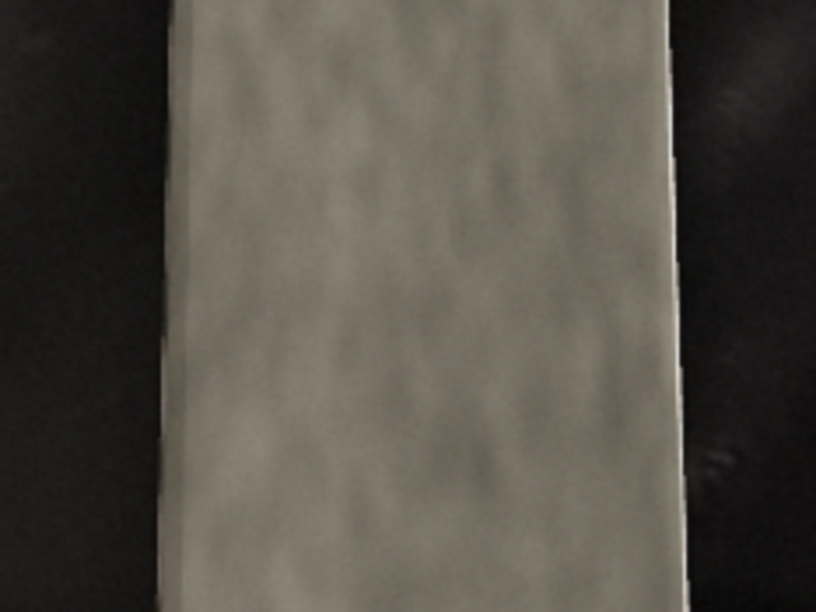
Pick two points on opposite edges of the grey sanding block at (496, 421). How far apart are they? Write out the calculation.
Actual size ≈ 5.1 cm
Edge pixels: (161, 421), (682, 421)
Size in pixels = 682 - 161 = 521 px
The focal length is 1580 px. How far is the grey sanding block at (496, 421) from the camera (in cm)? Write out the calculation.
Distance = focal length × actual size / size in pixels = 1580 × 5.1 / 521 = 15.5 cm
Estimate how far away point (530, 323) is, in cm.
15.7
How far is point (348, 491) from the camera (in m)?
0.15
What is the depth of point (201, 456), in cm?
15.5
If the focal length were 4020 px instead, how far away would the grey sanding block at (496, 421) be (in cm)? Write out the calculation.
Distance = focal length × actual size / size in pixels = 4020 × 5.1 / 521 = 39.4 cm
